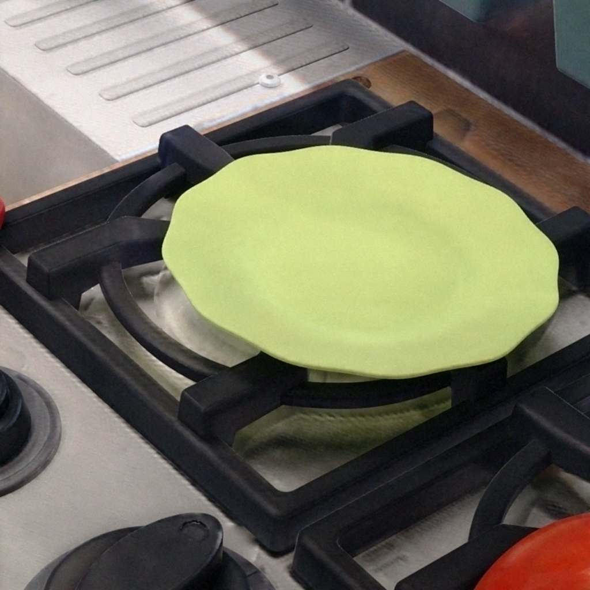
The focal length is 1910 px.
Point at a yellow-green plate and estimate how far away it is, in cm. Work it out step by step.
Pixel: (291, 242)
Edge pixels: (166, 234), (557, 290)
Size in pixels = √((557 − 166)² + (290 − 234)²) = 395 px
True size ≈ 9.6 cm
Depth = focal length × true size ÷ size in pixels = 1910 × 9.6 ÷ 395 = 46.4 cm
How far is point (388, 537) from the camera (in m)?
0.431
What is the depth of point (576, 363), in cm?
47.0
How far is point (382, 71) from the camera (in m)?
0.615
